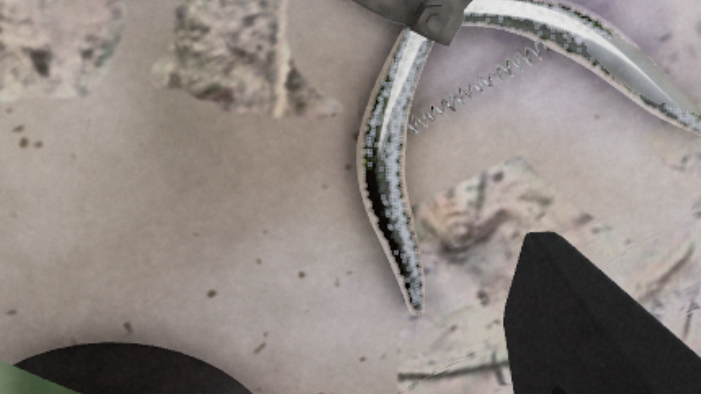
Which direction and how far sideways to align the fingertips with the spot at (301, 386)? Answer in centimetres. Leave out the unit. Positive means left. -> -3.8
How far forward of the tool tip is the spot at (301, 386), along the tool axis? Answer in centimetres. Leave out the unit. -> 18.0
Looking down the gripper's axis, how far ahead of the tips is the spot at (489, 182)? Answer in centimetres. Leave out the unit. -> 20.8
What's the horizontal offset of the spot at (489, 182) from the tool tip in this view? Answer in centimetres. Leave out the unit. Use signs: + is left. -> -10.6
